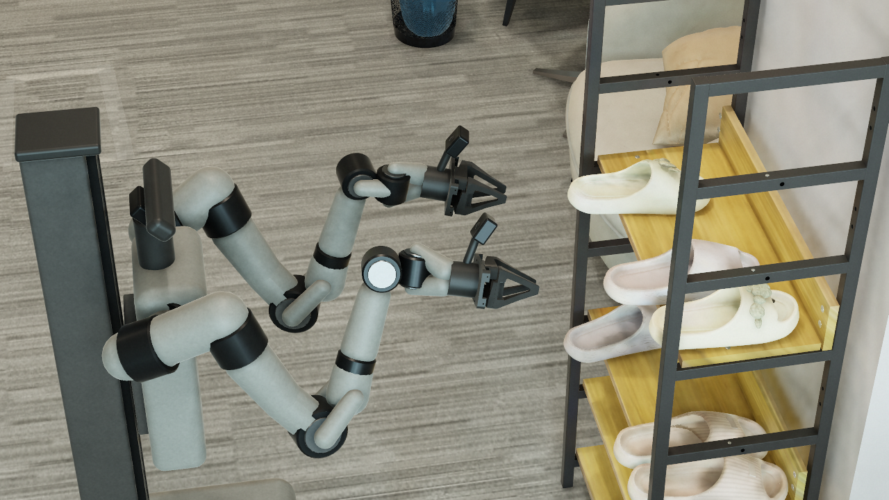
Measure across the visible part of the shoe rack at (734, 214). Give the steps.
Physical size ≈ 79.7 cm
Edges: (714, 458), (741, 20)
Size in pixels = √((741 - 714)² + (458 - 20)²) = 439 px
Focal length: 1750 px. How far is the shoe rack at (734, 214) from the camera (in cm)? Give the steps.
Depth = focal length × physical size / size in pixels = 1750 × 79.7 / 439 = 317.7 cm
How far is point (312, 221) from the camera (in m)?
4.49
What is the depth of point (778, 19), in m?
3.04
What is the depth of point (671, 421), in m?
3.18
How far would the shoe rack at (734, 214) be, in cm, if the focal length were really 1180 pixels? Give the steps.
Depth = focal length × physical size / size in pixels = 1180 × 79.7 / 439 = 214.2 cm
